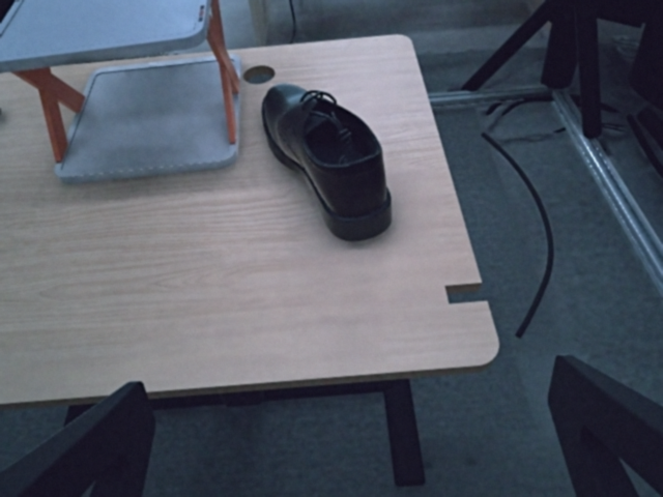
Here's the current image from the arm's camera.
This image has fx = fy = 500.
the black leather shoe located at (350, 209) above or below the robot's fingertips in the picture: above
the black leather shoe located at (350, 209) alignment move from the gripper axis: 0.7 inches right, 5.7 inches down
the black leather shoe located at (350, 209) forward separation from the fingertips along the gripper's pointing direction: 15.9 inches
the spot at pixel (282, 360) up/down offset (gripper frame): 9.9 inches down
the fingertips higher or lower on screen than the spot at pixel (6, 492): higher
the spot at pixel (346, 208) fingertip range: 16.9 inches
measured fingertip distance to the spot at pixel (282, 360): 15.2 inches
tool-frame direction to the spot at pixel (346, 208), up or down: down
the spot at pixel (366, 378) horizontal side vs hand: right
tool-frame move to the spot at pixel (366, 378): 1.2 inches right, 10.3 inches down, 10.8 inches forward
